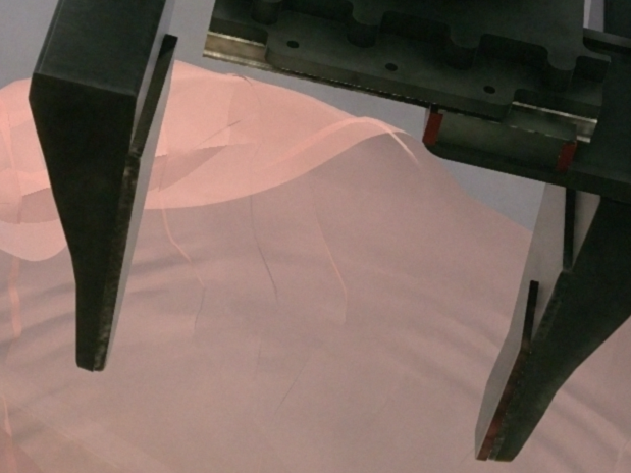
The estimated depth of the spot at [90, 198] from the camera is 54 cm.
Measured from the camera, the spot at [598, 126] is 53 cm away.
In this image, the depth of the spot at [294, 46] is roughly 51 cm.
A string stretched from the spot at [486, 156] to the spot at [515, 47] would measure 2 cm.
